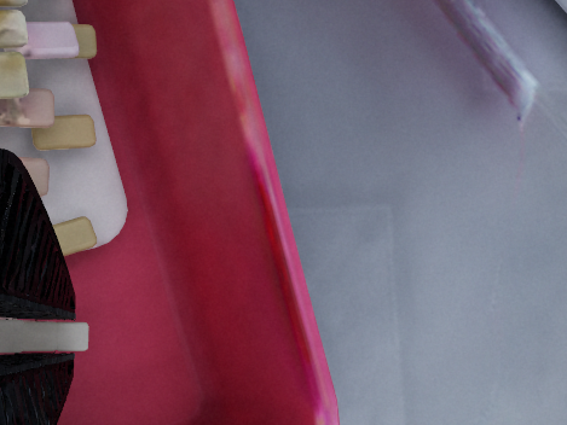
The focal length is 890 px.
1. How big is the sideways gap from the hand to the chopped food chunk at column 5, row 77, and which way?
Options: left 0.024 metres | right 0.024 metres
left 0.024 metres
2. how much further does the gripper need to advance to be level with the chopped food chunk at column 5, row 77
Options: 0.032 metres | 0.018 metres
0.018 metres
